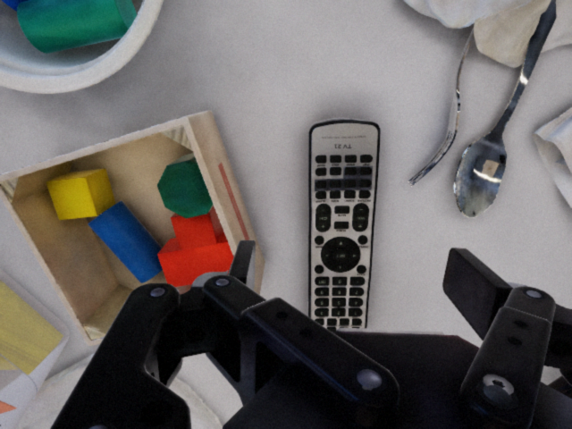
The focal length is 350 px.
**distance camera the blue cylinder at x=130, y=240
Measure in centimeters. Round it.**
26

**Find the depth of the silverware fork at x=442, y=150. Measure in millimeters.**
255

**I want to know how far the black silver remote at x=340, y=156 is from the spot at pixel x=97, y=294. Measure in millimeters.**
213

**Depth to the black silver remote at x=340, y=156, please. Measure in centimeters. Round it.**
25

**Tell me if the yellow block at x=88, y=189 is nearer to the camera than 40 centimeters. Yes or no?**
Yes

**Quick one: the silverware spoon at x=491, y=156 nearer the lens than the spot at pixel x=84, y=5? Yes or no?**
No

